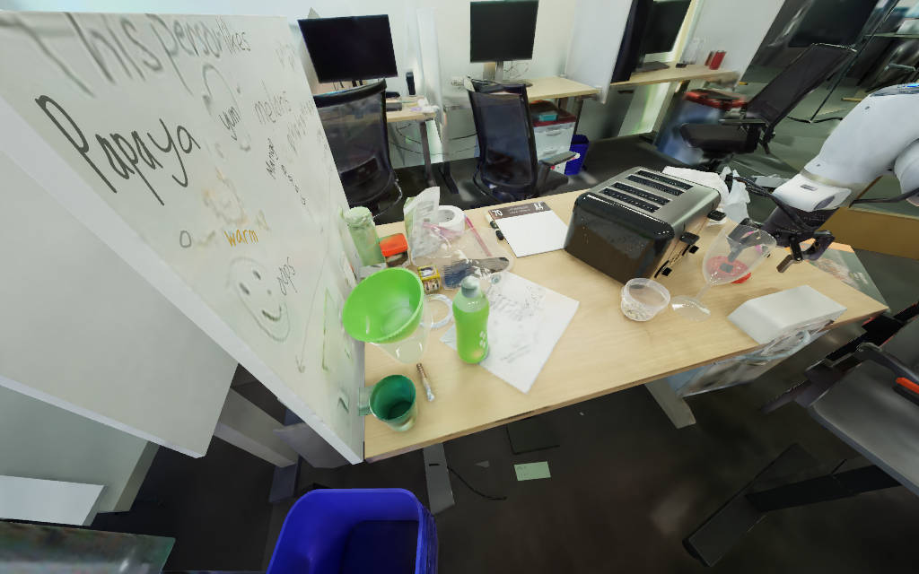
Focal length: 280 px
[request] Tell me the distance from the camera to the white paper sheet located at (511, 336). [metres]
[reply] approximately 0.625 metres
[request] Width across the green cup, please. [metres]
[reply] approximately 0.078 metres
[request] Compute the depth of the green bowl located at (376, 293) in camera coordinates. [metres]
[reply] approximately 0.540 metres
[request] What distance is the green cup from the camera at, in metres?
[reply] approximately 0.529 metres
